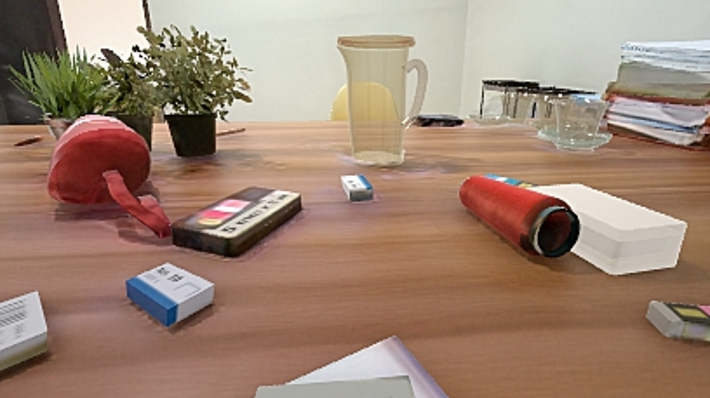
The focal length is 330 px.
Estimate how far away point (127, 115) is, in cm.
59.0
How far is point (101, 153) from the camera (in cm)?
35.5
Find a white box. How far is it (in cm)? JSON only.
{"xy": [602, 235], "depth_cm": 24.7}
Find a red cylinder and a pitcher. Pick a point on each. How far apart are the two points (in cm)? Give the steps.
Red cylinder: at (529, 230), depth: about 25.7 cm
Pitcher: at (373, 143), depth: about 52.3 cm
Gap in the image plane: about 13.5 cm
Depth gap = 52.3 - 25.7 = 26.6 cm
Total distance = sqrt(gap in the image plane^2 + depth gap^2) = sqrt(13.5^2 + 26.6^2) = 29.8 cm
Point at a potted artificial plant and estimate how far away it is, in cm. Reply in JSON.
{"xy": [187, 126], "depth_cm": 57.7}
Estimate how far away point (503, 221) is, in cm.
28.0
